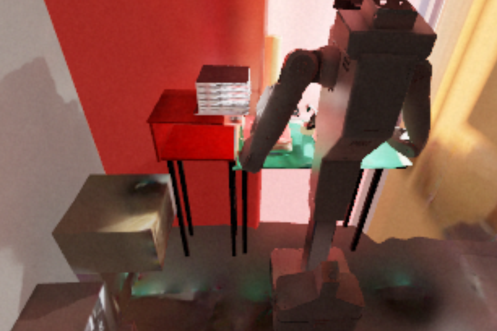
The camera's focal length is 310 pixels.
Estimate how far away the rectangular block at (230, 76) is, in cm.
148.2
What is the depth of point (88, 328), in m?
1.322
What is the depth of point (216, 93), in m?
1.441
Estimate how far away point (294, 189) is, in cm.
239.6
